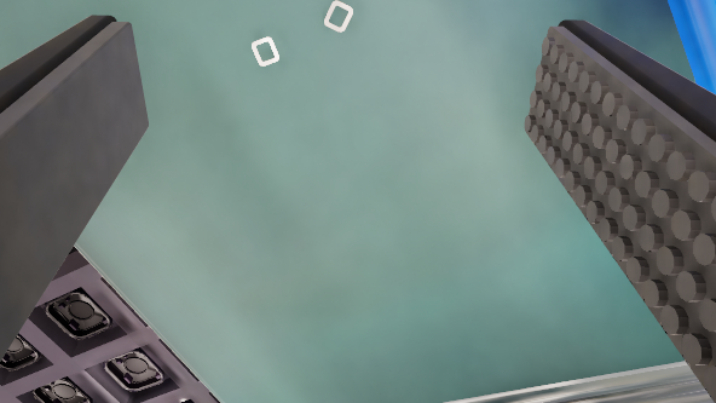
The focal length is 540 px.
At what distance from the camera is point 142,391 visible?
0.534m

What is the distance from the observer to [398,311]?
7.14 inches

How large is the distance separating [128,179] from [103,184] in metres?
0.073

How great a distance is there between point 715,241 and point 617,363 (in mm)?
165

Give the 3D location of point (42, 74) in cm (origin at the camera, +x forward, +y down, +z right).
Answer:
(6.7, -1.6, -4.1)

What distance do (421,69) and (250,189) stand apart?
5.7cm

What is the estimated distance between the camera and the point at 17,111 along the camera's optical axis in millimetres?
58

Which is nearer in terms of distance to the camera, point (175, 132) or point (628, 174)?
point (628, 174)

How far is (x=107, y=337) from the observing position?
484 millimetres

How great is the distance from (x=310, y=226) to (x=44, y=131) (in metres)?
0.103

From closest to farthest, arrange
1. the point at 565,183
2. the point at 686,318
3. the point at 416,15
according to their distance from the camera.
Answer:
the point at 686,318
the point at 565,183
the point at 416,15

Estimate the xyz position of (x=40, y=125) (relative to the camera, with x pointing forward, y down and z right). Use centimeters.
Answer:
(6.1, -0.9, -3.7)

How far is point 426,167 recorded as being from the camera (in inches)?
5.99

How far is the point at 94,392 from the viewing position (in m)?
0.511

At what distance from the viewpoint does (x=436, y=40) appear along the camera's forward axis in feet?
0.436

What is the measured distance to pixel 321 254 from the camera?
16.7cm

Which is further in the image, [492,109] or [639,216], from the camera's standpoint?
[492,109]

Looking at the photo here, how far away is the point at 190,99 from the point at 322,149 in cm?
3.7

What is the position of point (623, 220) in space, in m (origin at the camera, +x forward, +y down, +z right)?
(0.071, 0.002, 0.033)

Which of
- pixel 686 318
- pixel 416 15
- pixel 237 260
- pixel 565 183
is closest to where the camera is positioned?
pixel 686 318

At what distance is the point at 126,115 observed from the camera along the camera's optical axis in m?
0.089

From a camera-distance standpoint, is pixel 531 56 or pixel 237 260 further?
pixel 237 260

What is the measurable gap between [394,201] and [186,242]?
0.208 ft
